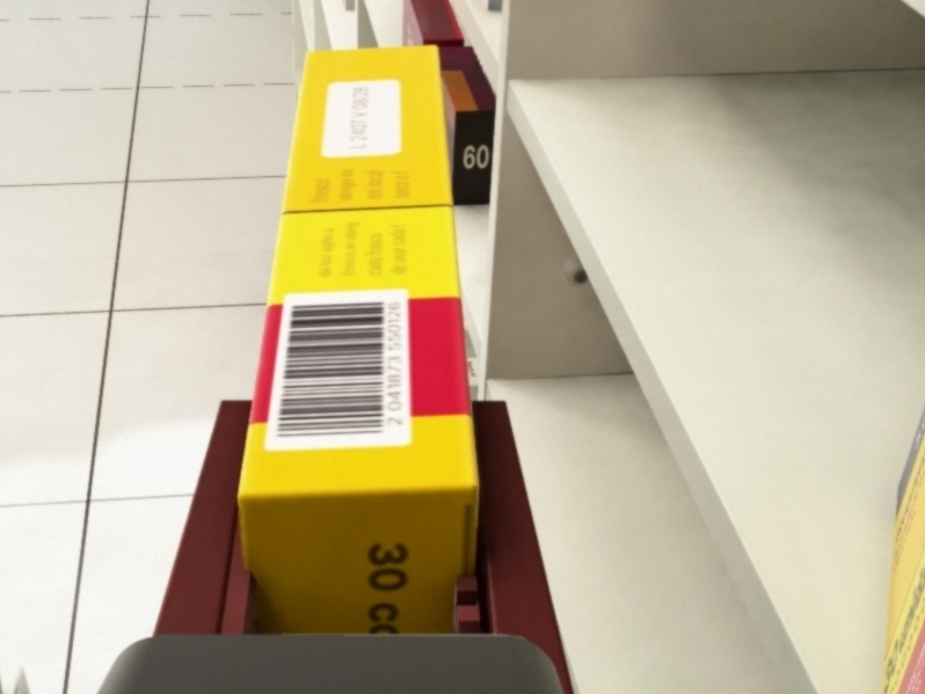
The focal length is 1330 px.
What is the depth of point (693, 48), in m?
0.539
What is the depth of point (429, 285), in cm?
15.4
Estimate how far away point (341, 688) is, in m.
0.063
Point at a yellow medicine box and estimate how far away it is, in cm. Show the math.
Position in the image: (379, 263)
Endpoints: (262, 340), (465, 340)
Size in the image = 465 - 262 = 203 px
Real size ≈ 2.2 cm
Distance = focal length · real size / size in the image = 1330 · 2.2 / 203 = 14.4 cm
